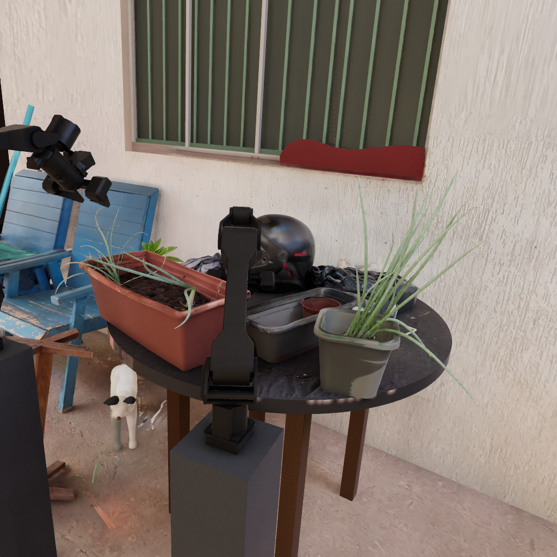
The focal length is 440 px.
Is point x=423, y=131 farther from the camera than the grey square pot at pixel x=344, y=376? Answer: yes
Which of the green onion seedling at pixel x=189, y=307 and point x=229, y=12 is at the greater distance from the camera? Answer: point x=229, y=12
Give the depth of point x=24, y=539 relative to the camera. (in feet) Just the number. Answer: 3.5
Along the viewing direction, how far away is point x=172, y=258 (feet)? Just the number. Answer: 4.4
Judging by depth only, is point x=18, y=438 nearer to the viewer than point x=197, y=259? Answer: yes
what's the real distance the green onion seedling at pixel x=189, y=307 to the grey square pot at pixel x=344, y=376
(in feet) Just the number. Answer: 1.1
